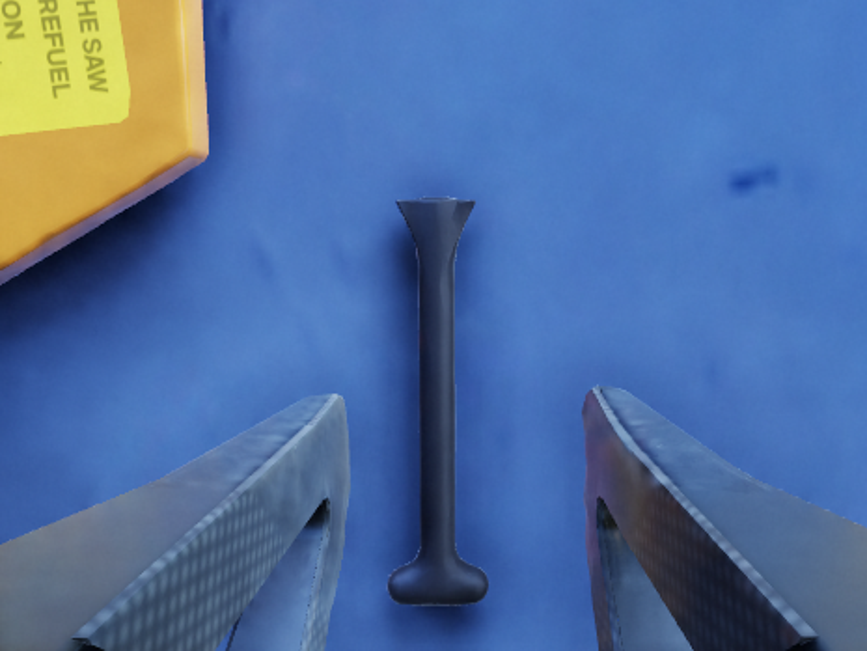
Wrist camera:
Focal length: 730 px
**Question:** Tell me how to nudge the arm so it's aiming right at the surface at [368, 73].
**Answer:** 0.6 inches to the left, 1.6 inches up

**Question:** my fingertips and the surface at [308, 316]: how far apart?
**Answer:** Approximately 1.2 inches

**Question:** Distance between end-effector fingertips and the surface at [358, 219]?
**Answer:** Approximately 1.4 inches

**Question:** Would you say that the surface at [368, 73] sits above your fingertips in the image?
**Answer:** Yes

